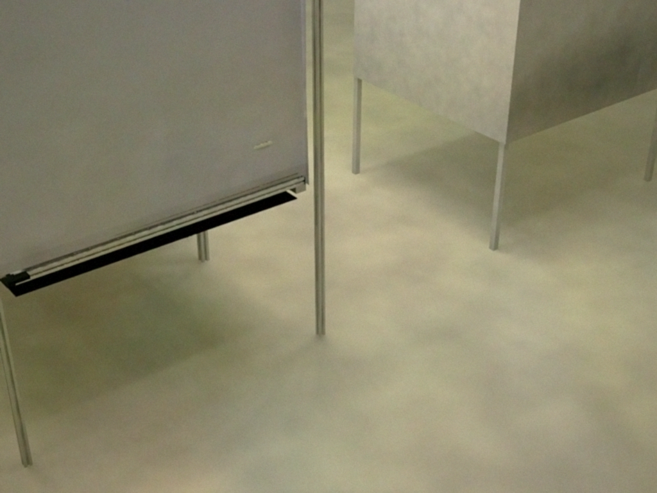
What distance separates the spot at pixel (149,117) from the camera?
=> Around 11.0 ft.
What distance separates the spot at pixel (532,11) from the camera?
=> Around 14.3 ft.
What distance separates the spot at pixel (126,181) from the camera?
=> Around 11.2 ft.
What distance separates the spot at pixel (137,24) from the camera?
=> Around 10.5 ft.
